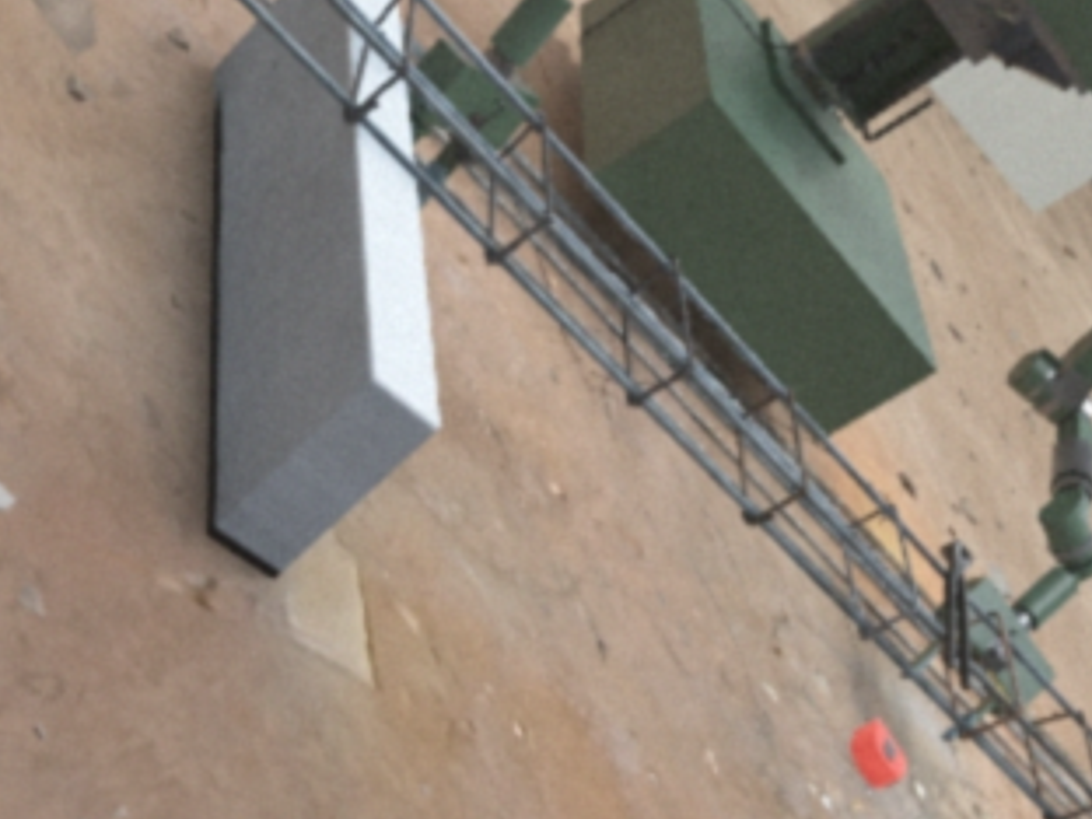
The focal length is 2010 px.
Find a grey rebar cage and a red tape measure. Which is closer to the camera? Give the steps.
Grey rebar cage: at (337, 5), depth ≈ 150.5 cm
Red tape measure: at (876, 761), depth ≈ 233.3 cm
Compare the depths: 150.5 < 233.3
Answer: grey rebar cage
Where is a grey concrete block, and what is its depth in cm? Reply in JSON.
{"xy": [309, 281], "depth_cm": 151.5}
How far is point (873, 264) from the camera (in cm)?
263.5
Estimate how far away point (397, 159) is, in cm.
159.8
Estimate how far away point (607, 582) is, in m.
2.030
